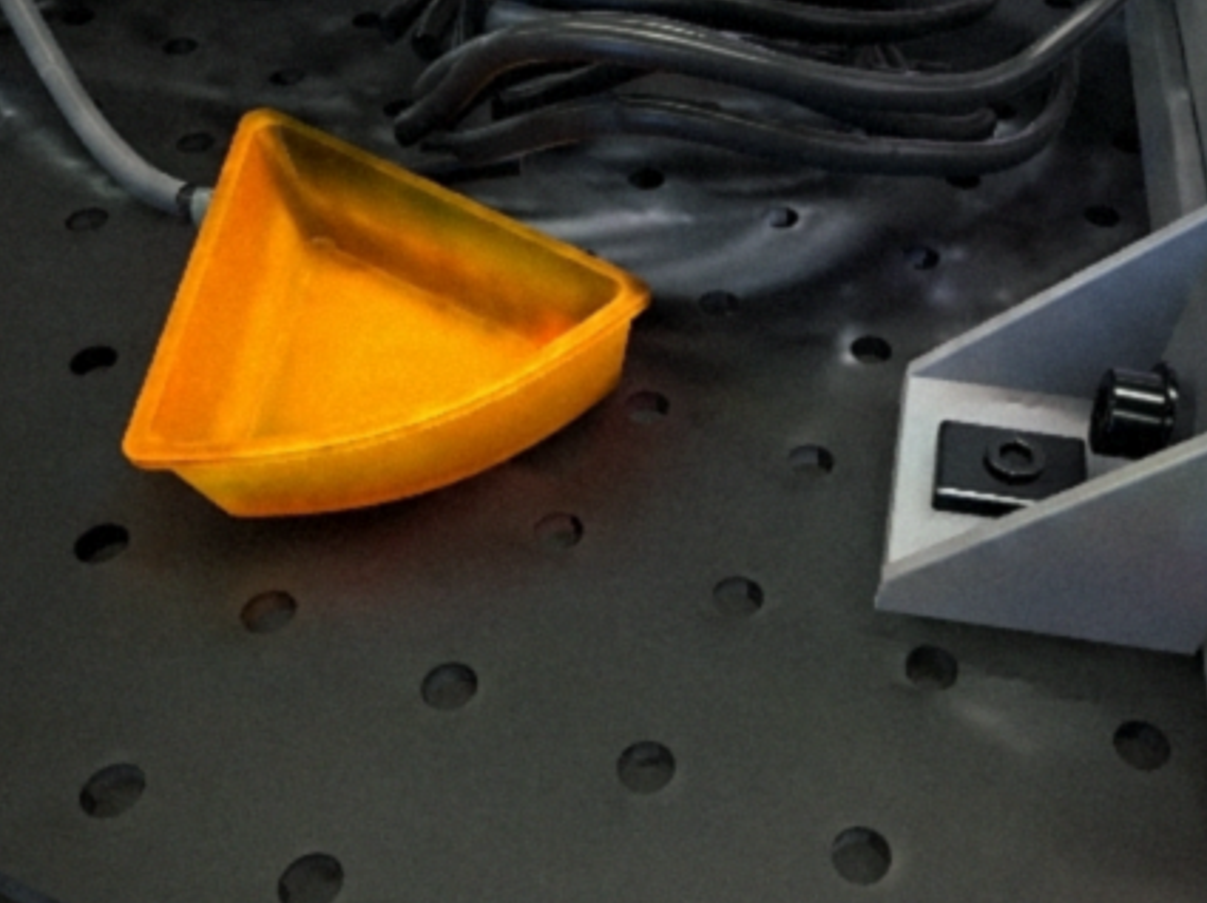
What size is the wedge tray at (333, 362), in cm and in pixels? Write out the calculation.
Real size ≈ 5.0 cm
Edges: (182, 279), (538, 441)
Size in the image = √((538 − 182)² + (441 − 279)²) = 391 px
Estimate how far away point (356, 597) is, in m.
0.144
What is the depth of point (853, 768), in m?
0.132
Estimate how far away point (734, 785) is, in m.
0.129
